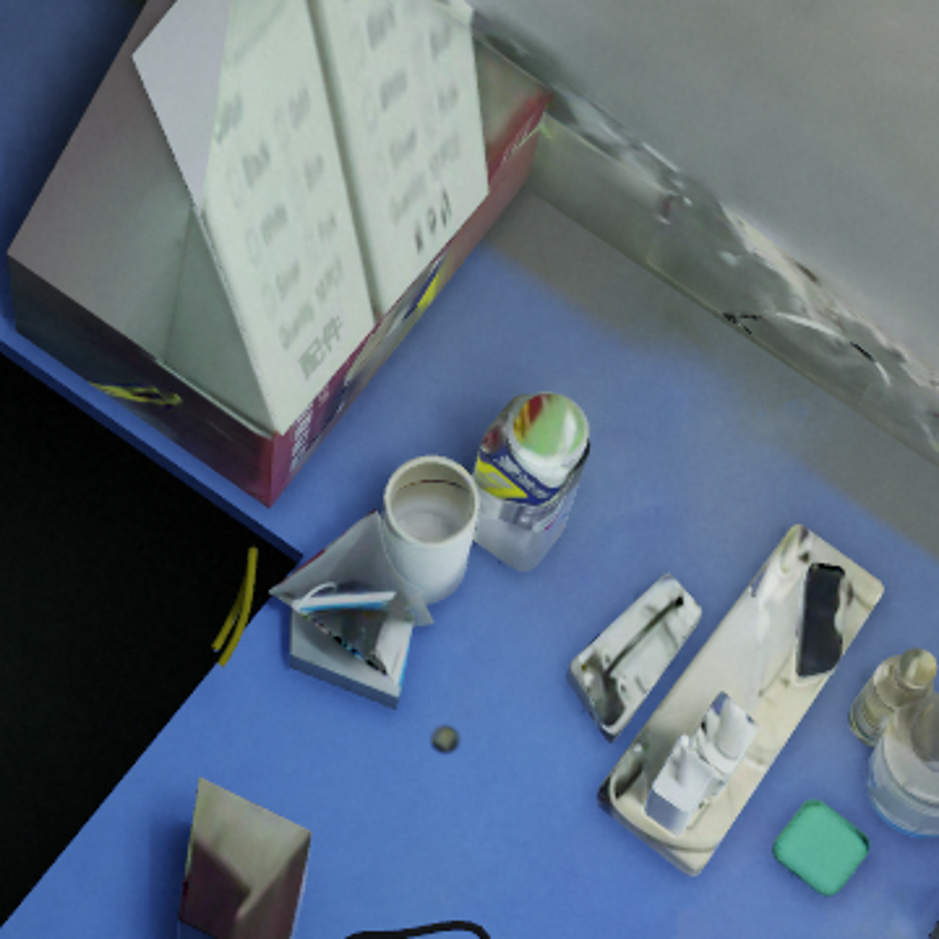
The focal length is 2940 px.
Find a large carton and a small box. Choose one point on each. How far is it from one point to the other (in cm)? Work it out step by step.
Large carton: at (272, 256), depth: about 176.6 cm
Small box: at (225, 862), depth: about 163.2 cm
Offset in the image plane: about 34.6 cm
Depth offset = 176.6 - 163.2 = 13.4 cm
Distance = sqrt(offset in the image plane^2 + depth offset^2) = sqrt(34.6^2 + 13.4^2) = 37.1 cm
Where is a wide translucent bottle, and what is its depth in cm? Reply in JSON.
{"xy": [890, 765], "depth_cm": 173.2}
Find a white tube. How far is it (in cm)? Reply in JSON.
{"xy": [418, 522], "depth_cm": 181.6}
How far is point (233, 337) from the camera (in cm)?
175.0
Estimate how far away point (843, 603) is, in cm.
178.2
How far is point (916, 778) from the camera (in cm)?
172.3
